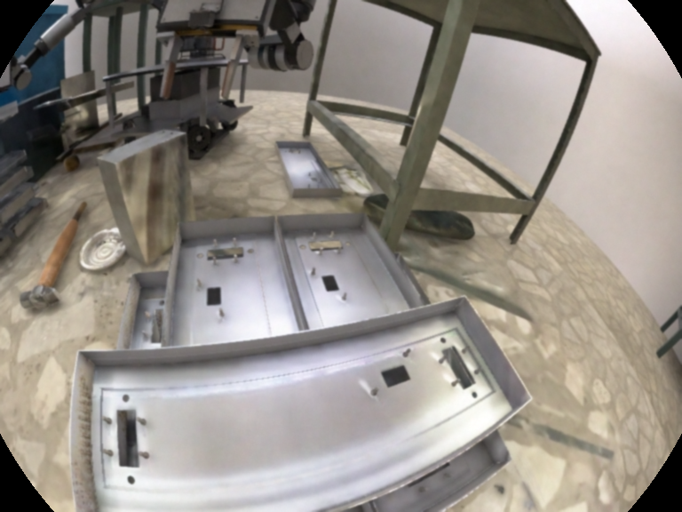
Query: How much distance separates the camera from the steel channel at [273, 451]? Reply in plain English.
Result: The range from the camera to the steel channel at [273, 451] is 14.8 cm.
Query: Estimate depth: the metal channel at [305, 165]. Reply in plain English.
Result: The distance between the lens and the metal channel at [305, 165] is 83.4 cm.
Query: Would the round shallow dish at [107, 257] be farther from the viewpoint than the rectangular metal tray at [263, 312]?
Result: yes
